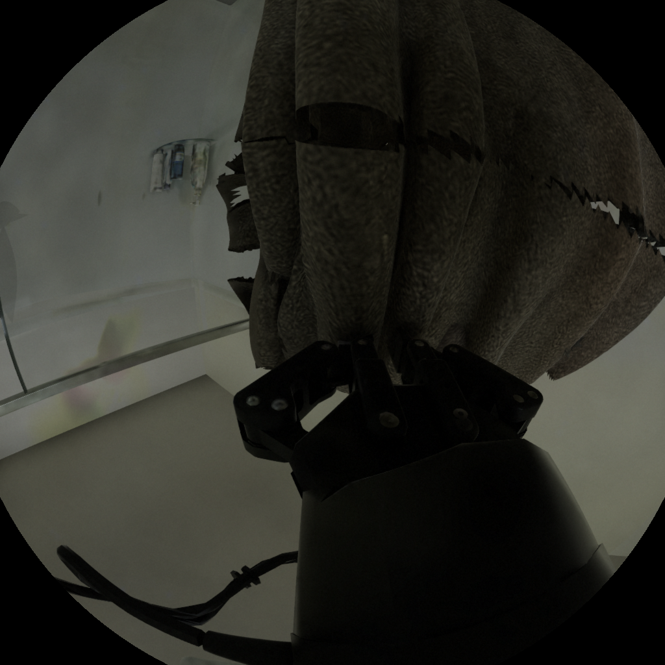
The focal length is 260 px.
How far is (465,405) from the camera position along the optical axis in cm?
7.8

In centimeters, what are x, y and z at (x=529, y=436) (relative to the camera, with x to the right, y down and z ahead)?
(45.4, 24.0, 43.1)

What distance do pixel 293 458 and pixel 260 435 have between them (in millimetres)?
20

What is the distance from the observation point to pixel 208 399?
3.750ft

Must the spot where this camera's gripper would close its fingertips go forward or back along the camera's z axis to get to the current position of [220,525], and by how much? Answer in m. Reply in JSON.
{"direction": "forward", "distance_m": 0.383}

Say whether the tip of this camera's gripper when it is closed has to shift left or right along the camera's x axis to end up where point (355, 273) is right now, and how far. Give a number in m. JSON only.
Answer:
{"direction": "left", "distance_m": 0.020}

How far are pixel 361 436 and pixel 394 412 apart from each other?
0.043 ft

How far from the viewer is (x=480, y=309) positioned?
0.17 meters

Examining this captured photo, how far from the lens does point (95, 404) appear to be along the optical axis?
822 mm

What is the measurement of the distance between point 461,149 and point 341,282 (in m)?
0.16

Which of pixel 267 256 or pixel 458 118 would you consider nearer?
pixel 458 118

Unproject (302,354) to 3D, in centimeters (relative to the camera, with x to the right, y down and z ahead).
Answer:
(-1.4, 1.0, 11.4)

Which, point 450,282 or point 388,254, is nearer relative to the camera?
point 388,254

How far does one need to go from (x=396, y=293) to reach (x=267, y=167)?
0.306ft

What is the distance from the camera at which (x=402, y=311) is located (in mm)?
140

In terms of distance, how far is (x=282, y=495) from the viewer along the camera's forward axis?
699 millimetres

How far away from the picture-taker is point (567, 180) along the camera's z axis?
0.249 ft

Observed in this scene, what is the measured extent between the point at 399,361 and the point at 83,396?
4.562 ft

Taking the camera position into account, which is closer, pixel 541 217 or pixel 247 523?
pixel 541 217

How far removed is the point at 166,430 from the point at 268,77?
1199mm

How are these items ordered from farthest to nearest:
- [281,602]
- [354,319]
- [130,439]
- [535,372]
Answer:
1. [130,439]
2. [281,602]
3. [535,372]
4. [354,319]

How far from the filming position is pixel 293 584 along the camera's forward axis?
416 mm

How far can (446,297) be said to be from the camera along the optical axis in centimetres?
16.5

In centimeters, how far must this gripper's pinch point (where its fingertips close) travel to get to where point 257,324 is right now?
8.5

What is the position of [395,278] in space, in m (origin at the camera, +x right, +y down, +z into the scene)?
(0.035, -0.030, 0.139)

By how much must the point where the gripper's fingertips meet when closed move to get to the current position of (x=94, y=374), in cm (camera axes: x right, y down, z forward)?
(-52.8, 9.0, 19.3)

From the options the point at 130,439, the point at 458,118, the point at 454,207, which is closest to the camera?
the point at 458,118
